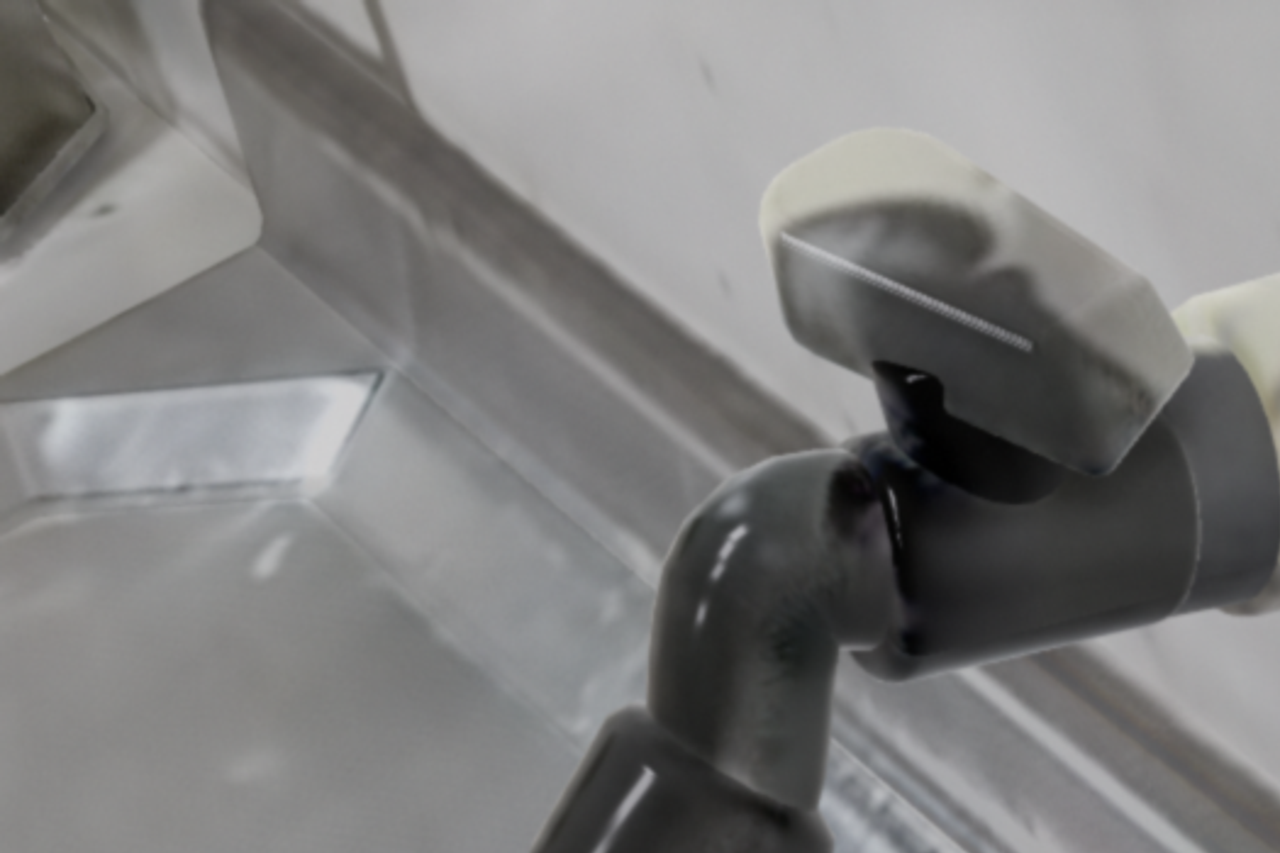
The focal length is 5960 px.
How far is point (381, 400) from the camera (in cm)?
99.3
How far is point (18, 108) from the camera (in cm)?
110.1
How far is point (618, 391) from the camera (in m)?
0.902
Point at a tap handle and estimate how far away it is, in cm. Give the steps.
Location: (898, 276)
Endpoints: (919, 370), (1029, 200)
Apparent span = sqrt((1029 - 919)^2 + (370 - 200)^2) = 202 px
Actual span ≈ 2.0 cm
Distance = focal length * actual span / apparent span = 5960 * 2.0 / 202 = 59.0 cm
